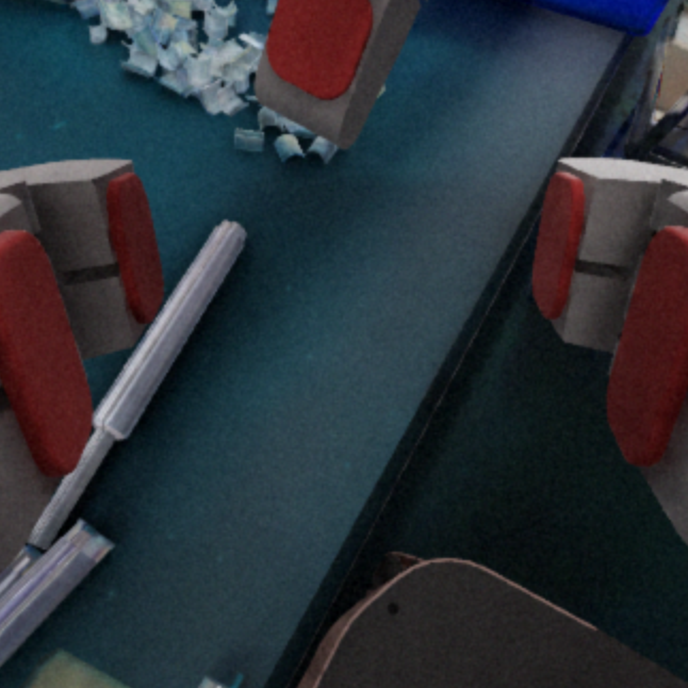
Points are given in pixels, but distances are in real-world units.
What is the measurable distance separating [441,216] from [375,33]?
9.1 centimetres

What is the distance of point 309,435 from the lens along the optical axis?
0.587ft

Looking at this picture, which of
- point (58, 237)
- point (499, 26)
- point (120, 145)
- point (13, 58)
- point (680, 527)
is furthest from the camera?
point (499, 26)

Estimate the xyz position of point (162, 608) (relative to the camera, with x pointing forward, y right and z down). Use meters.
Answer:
(0.143, -0.053, 0.078)

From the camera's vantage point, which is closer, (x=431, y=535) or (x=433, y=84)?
(x=433, y=84)

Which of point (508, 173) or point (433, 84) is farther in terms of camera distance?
point (433, 84)

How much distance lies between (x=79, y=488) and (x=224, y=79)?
0.656 ft

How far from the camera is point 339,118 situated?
179 mm

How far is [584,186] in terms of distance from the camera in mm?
111

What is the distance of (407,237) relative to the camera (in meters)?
0.236

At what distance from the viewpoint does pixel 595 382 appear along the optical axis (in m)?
1.009

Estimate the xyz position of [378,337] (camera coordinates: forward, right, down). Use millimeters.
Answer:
(205, 14, -1)

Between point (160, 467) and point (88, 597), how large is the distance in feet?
0.140

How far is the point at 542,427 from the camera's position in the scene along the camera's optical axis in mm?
938

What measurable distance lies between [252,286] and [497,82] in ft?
0.652

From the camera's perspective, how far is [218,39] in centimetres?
28.6

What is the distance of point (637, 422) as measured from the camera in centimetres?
6.9
